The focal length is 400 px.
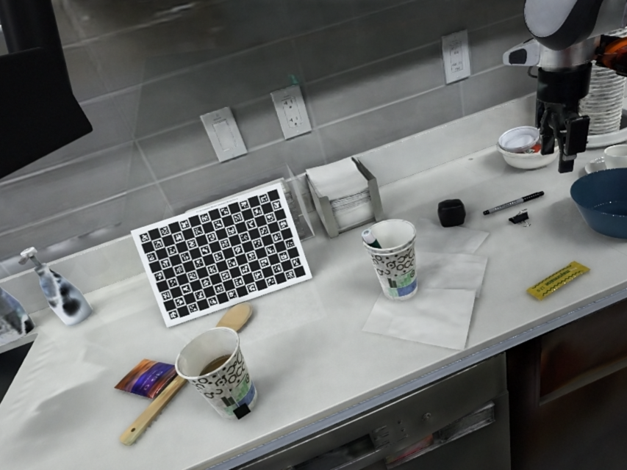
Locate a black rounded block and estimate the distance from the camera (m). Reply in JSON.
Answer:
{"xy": [455, 217], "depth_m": 0.816}

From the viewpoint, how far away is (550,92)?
604 millimetres

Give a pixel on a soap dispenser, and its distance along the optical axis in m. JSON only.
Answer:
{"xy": [65, 295], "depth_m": 0.893}

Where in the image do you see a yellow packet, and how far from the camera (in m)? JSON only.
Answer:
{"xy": [554, 281], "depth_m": 0.618}

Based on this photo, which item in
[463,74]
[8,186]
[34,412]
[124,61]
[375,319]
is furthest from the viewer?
[463,74]

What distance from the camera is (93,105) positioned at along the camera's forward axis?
34.16 inches

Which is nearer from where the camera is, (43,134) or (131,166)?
(43,134)

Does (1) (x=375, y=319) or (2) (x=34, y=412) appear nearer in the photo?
(1) (x=375, y=319)

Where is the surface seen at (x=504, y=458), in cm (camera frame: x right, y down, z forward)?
(36.3, 42.5, 73.8)

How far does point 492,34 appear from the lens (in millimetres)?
989

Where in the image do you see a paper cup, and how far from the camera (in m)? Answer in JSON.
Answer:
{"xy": [400, 230], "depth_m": 0.686}

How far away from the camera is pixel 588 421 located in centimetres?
78.2

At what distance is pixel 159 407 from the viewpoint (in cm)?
63.5

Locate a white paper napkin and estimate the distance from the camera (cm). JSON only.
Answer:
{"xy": [434, 308], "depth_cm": 65.0}

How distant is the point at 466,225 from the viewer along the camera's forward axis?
2.717ft

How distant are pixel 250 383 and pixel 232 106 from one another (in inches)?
24.63

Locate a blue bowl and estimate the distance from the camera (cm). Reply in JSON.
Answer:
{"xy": [614, 207], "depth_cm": 73.2}

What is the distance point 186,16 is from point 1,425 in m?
0.83

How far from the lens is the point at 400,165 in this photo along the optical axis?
1.07m

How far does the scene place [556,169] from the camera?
91.4 cm

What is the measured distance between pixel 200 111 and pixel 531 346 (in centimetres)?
81.8

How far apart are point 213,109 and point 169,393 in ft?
1.99

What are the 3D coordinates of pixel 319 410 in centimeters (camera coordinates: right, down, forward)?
(0.9, 24.6, 55.7)
